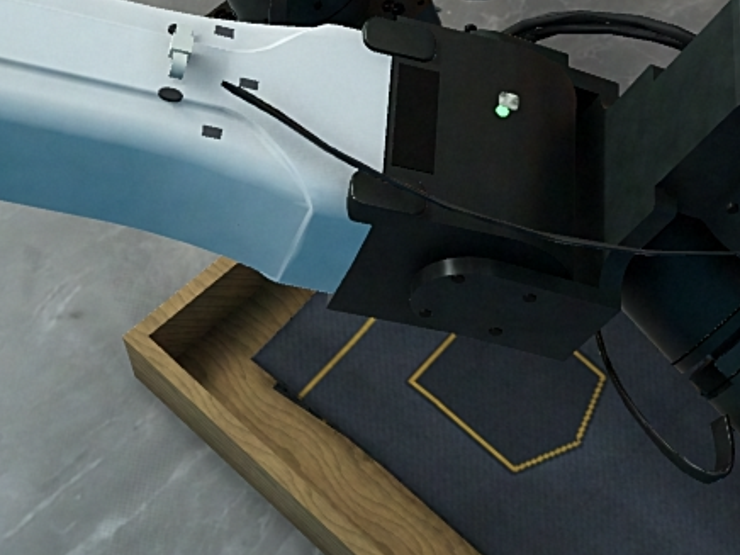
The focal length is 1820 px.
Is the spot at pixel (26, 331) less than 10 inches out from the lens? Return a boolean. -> False
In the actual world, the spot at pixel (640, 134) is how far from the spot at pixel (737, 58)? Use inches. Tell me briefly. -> approx 2.0 inches
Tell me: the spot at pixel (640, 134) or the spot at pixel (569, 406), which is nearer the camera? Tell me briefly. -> Pretty sure it's the spot at pixel (640, 134).
